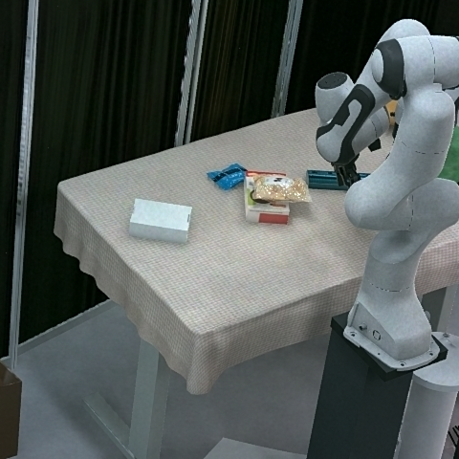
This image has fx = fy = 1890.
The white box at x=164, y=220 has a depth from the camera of 14 ft.
